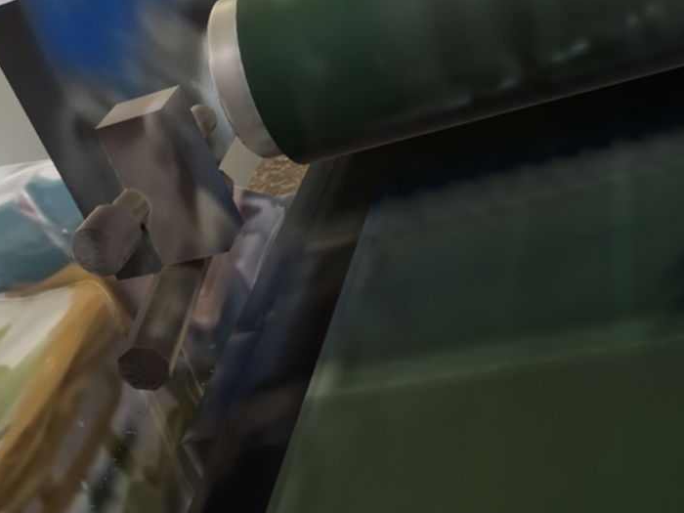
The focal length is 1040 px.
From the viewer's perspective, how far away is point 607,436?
212 millimetres

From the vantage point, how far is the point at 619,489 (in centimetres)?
19.9

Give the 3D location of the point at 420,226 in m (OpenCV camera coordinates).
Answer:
(0.024, -0.009, 0.318)

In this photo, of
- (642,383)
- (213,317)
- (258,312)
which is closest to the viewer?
(642,383)

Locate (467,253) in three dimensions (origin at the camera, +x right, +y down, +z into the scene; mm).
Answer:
(35, -1, 294)

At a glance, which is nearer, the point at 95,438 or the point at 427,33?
the point at 427,33

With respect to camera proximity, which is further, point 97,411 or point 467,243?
point 97,411

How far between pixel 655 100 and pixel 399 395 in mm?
145

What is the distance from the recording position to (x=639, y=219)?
27.7cm

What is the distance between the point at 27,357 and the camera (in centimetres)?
91.3

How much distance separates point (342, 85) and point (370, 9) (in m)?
0.019

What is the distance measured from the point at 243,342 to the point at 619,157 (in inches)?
4.84

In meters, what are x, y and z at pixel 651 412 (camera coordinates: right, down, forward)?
(0.063, 0.032, 0.213)

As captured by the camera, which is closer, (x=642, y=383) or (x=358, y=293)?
(x=642, y=383)

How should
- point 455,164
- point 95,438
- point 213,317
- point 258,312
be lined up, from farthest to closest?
point 213,317 → point 95,438 → point 455,164 → point 258,312

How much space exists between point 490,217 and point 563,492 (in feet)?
0.389

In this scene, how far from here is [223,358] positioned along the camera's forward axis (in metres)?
0.303

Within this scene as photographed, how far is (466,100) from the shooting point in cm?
25.0

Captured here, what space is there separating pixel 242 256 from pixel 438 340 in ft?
2.981

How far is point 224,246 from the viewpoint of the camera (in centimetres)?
23.9

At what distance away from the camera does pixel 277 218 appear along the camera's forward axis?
4.083 ft

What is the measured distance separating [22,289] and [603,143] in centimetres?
80.7

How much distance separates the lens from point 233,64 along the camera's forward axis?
269 millimetres
